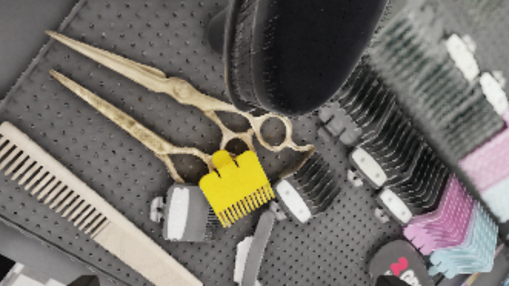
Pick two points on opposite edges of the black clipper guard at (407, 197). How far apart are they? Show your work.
Real size: about 7.5 cm
Endpoints: (384, 224), (441, 162)
Size in pixels = sqrt((441 - 384)^2 + (224 - 162)^2) = 84 px
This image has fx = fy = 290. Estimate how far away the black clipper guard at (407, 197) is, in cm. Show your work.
Depth = focal length * real size / size in pixels = 290 * 7.5 / 84 = 25.9 cm
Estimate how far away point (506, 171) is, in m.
0.221
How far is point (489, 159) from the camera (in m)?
0.223
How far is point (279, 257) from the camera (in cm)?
25.4
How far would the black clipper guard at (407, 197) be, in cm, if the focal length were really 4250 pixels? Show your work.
Depth = focal length * real size / size in pixels = 4250 * 7.5 / 84 = 379.5 cm
